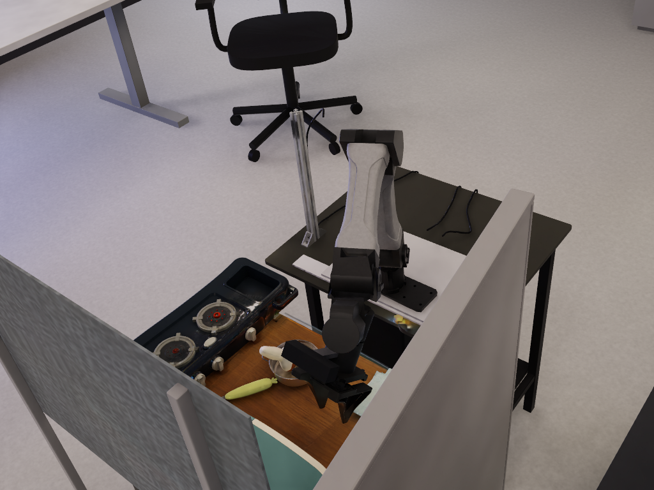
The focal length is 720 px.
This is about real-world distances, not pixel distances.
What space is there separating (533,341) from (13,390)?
64.27 inches

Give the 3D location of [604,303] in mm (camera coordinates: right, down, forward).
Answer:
(913, 192, 2357)

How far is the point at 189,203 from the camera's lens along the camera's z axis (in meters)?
3.043

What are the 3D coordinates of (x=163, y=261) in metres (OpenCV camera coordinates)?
(-0.630, 0.065, 2.755)

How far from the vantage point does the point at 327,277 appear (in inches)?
61.76

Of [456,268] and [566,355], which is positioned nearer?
[456,268]

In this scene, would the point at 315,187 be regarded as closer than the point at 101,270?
No

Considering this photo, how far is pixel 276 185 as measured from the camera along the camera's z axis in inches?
121.14

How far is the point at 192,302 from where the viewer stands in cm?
148.7

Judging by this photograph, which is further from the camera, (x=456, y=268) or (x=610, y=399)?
(x=610, y=399)

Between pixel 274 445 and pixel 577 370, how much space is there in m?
1.373

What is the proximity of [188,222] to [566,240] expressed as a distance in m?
1.479

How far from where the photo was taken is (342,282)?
1.112m

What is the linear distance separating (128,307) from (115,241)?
415 mm

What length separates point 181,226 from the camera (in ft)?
9.574

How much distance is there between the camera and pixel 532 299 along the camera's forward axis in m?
2.404

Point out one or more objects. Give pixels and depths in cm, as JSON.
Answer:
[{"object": "black toy stove", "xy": [197, 319], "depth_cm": 144.1}]

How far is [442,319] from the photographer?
98.2 cm
